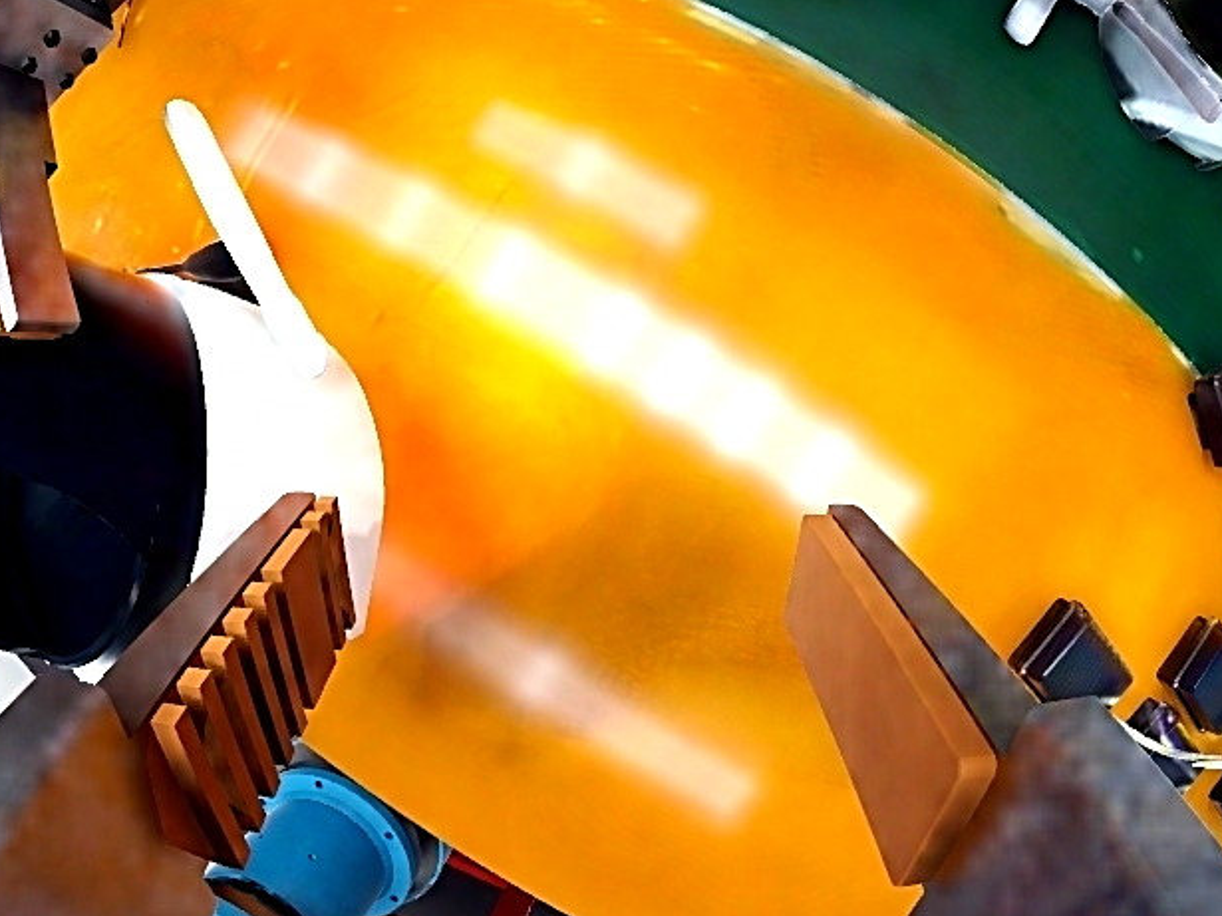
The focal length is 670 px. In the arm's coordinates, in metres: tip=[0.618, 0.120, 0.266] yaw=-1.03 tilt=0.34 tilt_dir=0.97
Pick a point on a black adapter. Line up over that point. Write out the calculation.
Black adapter: pixel (1171, 732)
Where the gripper would land: (646, 460)
Offset right in the image ≈ 0.279 m
Offset up in the image ≈ -0.118 m
Image right, in the arm's axes = (cos(yaw), sin(yaw)) = (cos(-1.03), sin(-1.03)) = (0.515, -0.857)
Image up, in the arm's axes = (-sin(yaw), cos(yaw)) = (0.857, 0.515)
Move = offset right × image right + offset up × image up = 0.279 × (0.515, -0.857) + (-0.118) × (0.857, 0.515) = (0.043, -0.300) m
New position = tip + move = (0.618, 0.120) + (0.043, -0.300) = (0.661, -0.180) m
Distance to move = √(0.043² + (-0.300)²) = 0.303 m
Lined up to begin with (within 0.02 m)? 0.303 ≥ 0.02, so no
